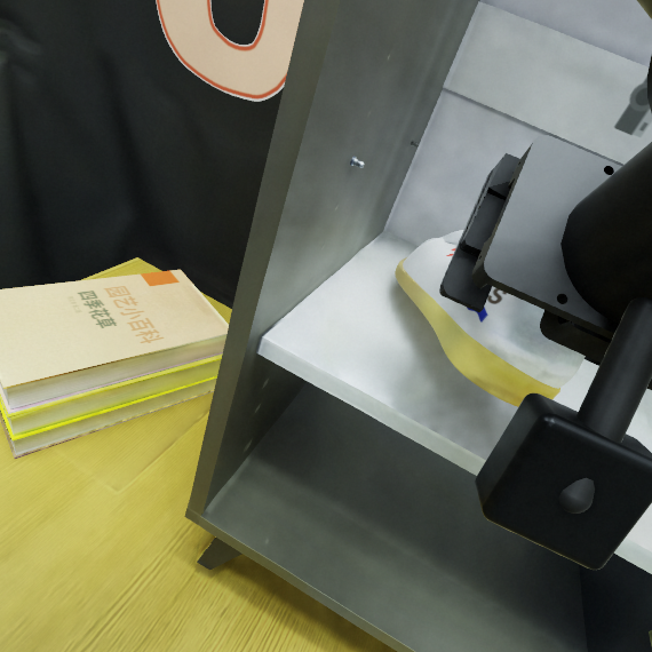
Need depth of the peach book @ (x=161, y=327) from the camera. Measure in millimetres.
577 mm.

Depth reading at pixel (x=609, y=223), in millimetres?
129 mm.

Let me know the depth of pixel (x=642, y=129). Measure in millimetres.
379 mm.

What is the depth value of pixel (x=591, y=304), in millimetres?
150 mm.

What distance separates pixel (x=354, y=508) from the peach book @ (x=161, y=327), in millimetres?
338 mm.

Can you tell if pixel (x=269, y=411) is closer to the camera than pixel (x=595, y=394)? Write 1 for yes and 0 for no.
0

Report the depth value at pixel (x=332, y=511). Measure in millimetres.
425 mm.

